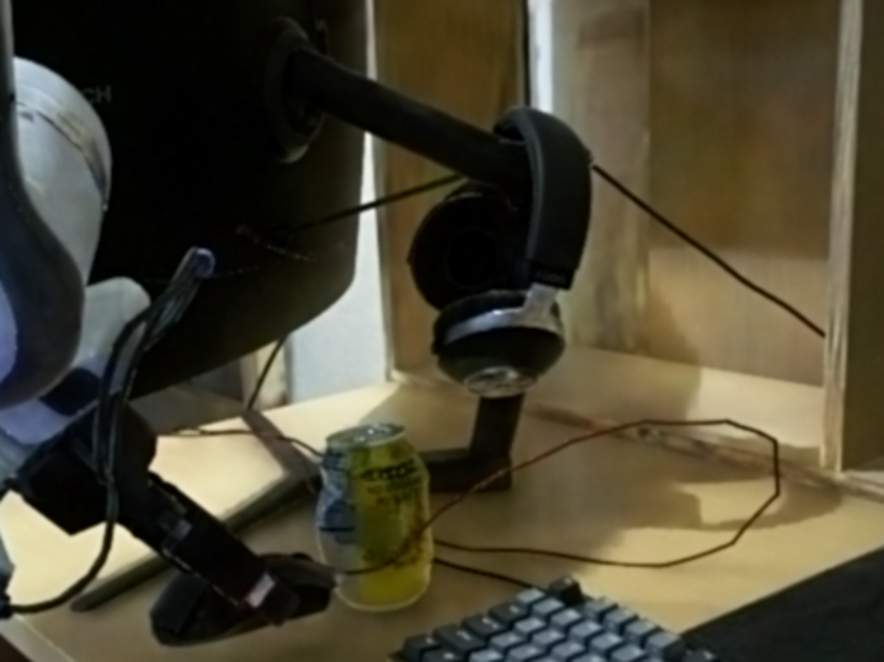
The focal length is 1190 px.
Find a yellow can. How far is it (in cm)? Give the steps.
Position in the image: (381, 468)
Edge pixels: (321, 496), (426, 496)
Apparent size = 426 - 321 = 105 px
True size ≈ 6.9 cm
Depth = focal length × true size / apparent size = 1190 × 6.9 / 105 = 78.2 cm
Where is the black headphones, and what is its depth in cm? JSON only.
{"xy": [446, 248], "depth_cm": 100.2}
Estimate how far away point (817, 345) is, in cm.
122.0
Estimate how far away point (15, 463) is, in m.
0.573
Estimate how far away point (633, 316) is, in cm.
147.0
